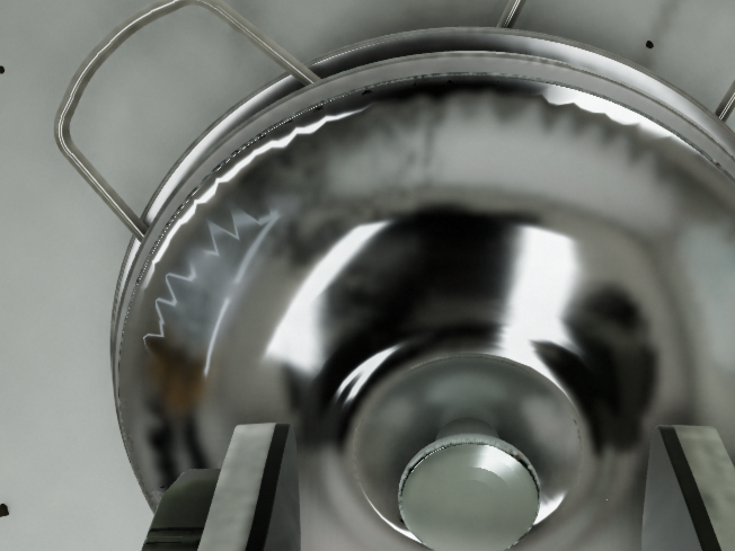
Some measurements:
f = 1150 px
<question>which of the metal pot located at [124, 28] and the spot at pixel [52, 510] does the camera see from farther away
Reply in plain English.</question>
<answer>The farther one is the spot at pixel [52, 510].</answer>
<question>which of the spot at pixel [43, 491] and the spot at pixel [224, 254] does the camera see from farther away
Reply in plain English.</question>
<answer>The farther one is the spot at pixel [43, 491].</answer>
<question>depth of the spot at pixel [545, 473]
Answer in centimeters. Reply in plain English.</question>
<answer>Its depth is about 15.2 centimetres.</answer>
<question>Say the depth of the spot at pixel [414, 392]. Answer in centimeters. Reply in plain English.</question>
<answer>Roughly 14.8 centimetres from the viewpoint.</answer>
<question>From the camera, how far is the spot at pixel [579, 440] in centimeters? Reply in plain English.</question>
<answer>The spot at pixel [579, 440] sits about 14.8 centimetres away.</answer>
